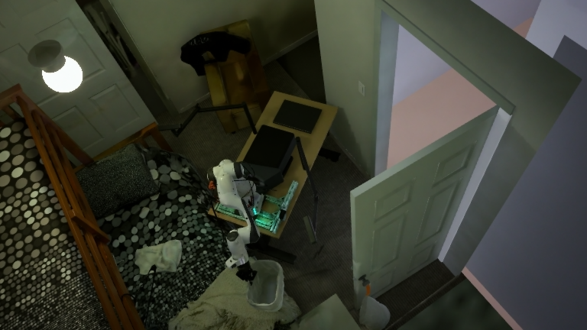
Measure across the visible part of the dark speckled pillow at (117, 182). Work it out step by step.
Real span: about 41.5 cm
Edge pixels: (106, 156), (127, 203)
Apparent span = sqrt((127 - 106)^2 + (203 - 156)^2) = 51 px
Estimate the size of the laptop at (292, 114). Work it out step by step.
Real span: about 34.2 cm
Edge pixels: (278, 110), (317, 122)
Apparent span = sqrt((317 - 278)^2 + (122 - 110)^2) = 41 px
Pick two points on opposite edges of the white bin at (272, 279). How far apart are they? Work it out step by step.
Real span: about 28.2 cm
Edge pixels: (263, 310), (268, 259)
Apparent span = sqrt((268 - 263)^2 + (310 - 259)^2) = 51 px
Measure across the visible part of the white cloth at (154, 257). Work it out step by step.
Real span: about 33.8 cm
Edge pixels: (135, 259), (181, 255)
Apparent span = sqrt((181 - 135)^2 + (259 - 255)^2) = 46 px
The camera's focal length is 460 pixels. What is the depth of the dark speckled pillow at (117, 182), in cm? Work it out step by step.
Depth = focal length * real span / apparent span = 460 * 41.5 / 51 = 374.3 cm
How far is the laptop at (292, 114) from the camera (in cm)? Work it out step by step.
Depth = focal length * real span / apparent span = 460 * 34.2 / 41 = 383.7 cm
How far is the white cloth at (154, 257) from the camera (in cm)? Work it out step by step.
Depth = focal length * real span / apparent span = 460 * 33.8 / 46 = 338.0 cm
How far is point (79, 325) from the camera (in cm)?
219.4
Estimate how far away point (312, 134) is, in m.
3.612
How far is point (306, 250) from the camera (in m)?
3.943
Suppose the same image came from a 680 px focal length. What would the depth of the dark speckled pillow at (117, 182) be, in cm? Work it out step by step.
Depth = focal length * real span / apparent span = 680 * 41.5 / 51 = 553.3 cm
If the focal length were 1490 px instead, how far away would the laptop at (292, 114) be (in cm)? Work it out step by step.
Depth = focal length * real span / apparent span = 1490 * 34.2 / 41 = 1242.9 cm
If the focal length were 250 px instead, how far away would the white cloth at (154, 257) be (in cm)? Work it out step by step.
Depth = focal length * real span / apparent span = 250 * 33.8 / 46 = 183.7 cm
